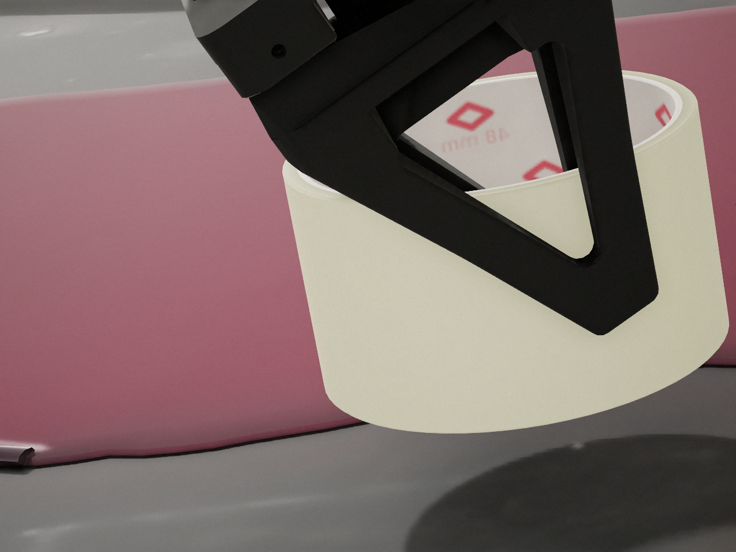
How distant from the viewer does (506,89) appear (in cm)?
58.7

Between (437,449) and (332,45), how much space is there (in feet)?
0.485

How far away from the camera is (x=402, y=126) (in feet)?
1.607

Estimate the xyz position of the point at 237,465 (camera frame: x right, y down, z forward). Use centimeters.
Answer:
(-2.9, 4.2, 60.9)

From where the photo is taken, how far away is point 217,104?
2.967ft

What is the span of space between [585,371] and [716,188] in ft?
0.718

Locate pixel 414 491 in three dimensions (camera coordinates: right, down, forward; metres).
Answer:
(0.010, 0.046, 0.578)

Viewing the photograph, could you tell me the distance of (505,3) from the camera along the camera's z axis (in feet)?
1.562

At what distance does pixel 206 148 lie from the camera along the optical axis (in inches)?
33.72

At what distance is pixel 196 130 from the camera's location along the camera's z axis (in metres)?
0.878

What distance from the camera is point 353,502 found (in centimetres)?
57.8

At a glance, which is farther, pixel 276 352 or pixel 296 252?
pixel 296 252

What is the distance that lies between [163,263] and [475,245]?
26.0 cm

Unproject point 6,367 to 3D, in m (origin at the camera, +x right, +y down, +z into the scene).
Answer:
(-0.092, 0.023, 0.691)

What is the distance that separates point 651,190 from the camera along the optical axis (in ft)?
1.716

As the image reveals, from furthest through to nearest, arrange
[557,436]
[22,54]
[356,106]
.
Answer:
[22,54]
[557,436]
[356,106]

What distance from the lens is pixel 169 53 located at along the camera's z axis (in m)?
0.994

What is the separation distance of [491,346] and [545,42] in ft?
0.221

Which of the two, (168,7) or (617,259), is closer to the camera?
(617,259)

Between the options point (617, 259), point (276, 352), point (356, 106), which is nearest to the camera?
point (356, 106)

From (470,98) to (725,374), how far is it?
0.087 m

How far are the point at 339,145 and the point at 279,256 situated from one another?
0.261 metres

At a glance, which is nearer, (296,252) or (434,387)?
(434,387)
